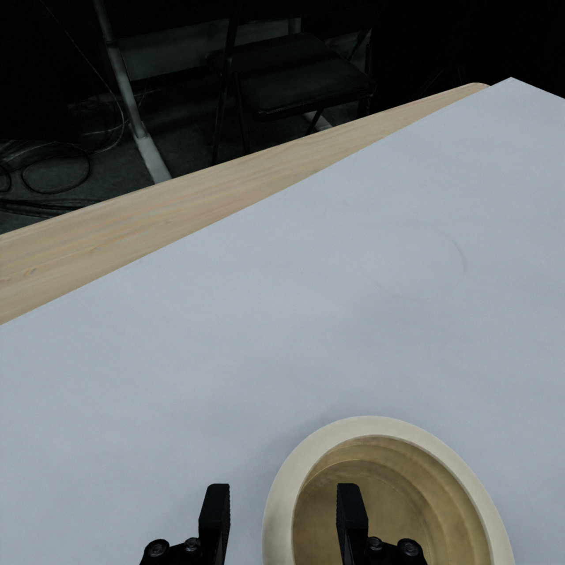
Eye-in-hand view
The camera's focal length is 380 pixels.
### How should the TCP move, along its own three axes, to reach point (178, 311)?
Left by 3.6in; up by 1.0in; forward by 8.1in.

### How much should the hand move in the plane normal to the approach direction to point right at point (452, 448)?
Right by 4.6in; down by 1.9in.

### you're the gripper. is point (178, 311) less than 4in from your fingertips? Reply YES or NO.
NO.

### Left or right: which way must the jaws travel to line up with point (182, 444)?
Left.

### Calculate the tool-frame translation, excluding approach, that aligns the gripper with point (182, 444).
Left by 2.8in; down by 2.0in.

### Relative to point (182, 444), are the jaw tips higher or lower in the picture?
Lower.

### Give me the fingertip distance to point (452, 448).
6.7in.

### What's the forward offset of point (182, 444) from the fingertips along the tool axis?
4.8in.

